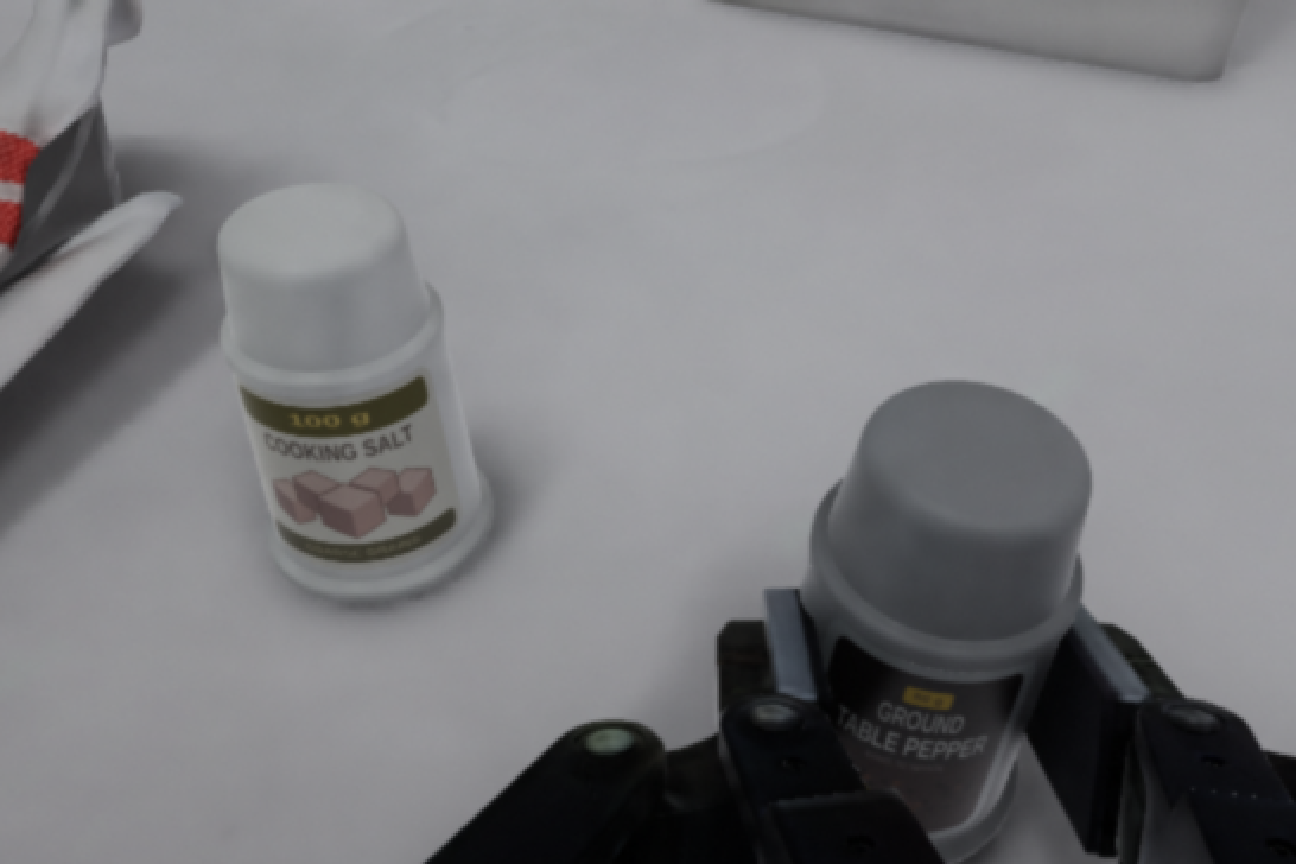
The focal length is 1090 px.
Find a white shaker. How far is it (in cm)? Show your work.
Location: (359, 390)
Edge pixels: (295, 185), (398, 597)
Apparent size = √((398 − 295)² + (597 − 185)²) = 425 px
Actual size ≈ 7.6 cm
Depth = focal length × actual size ÷ apparent size = 1090 × 7.6 ÷ 425 = 19.5 cm
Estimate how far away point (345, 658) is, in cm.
19.9
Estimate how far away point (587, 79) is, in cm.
38.3
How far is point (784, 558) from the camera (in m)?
0.22
